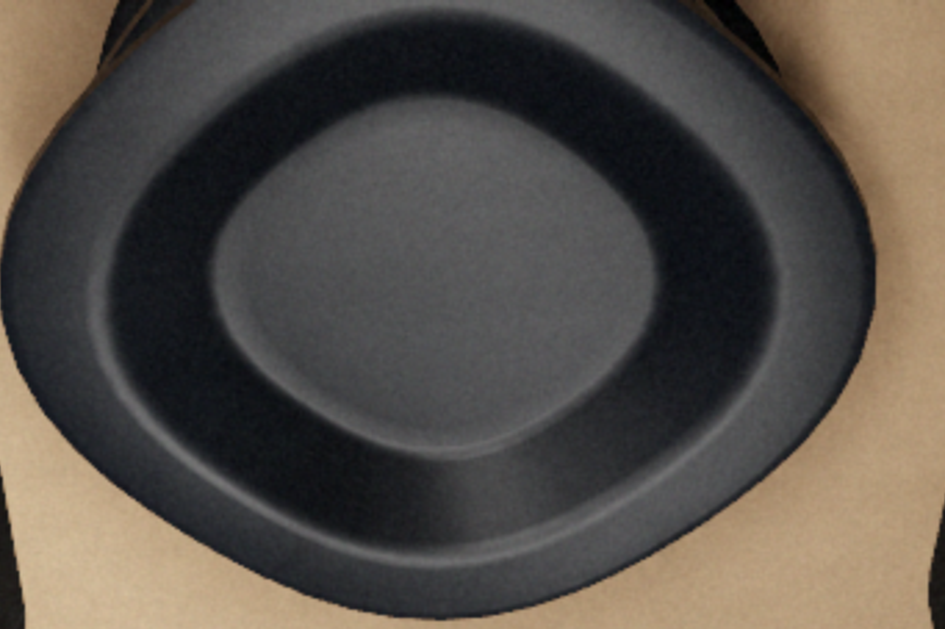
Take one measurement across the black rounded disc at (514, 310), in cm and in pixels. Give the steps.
Real span ≈ 6.9 cm
Edges: (0, 310), (872, 310)
Span in the image = 872 − 0 = 872 px
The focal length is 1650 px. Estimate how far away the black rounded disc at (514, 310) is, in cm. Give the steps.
Depth = focal length × real span ÷ span in the image = 1650 × 6.9 ÷ 872 = 13.1 cm
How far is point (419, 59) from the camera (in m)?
0.121
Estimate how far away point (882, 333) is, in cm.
15.5
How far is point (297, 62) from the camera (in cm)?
11.9
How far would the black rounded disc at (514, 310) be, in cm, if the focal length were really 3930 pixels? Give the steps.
Depth = focal length × real span ÷ span in the image = 3930 × 6.9 ÷ 872 = 31.1 cm
